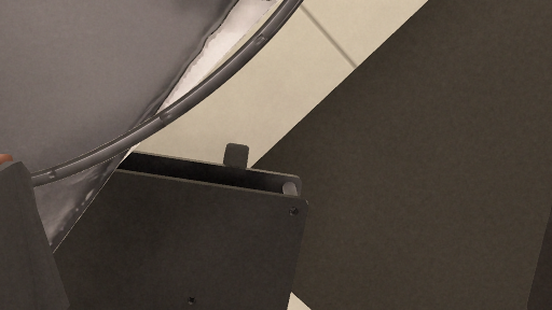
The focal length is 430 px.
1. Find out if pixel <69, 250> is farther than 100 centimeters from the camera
no
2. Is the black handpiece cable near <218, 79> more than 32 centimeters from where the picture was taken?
no
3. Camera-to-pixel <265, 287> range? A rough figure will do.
roughly 61 centimeters
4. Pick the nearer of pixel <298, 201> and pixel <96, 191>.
pixel <96, 191>
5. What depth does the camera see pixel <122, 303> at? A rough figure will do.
roughly 61 centimeters
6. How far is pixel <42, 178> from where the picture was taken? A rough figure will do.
roughly 15 centimeters
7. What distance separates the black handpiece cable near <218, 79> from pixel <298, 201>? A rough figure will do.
roughly 44 centimeters
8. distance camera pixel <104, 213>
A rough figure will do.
roughly 57 centimeters
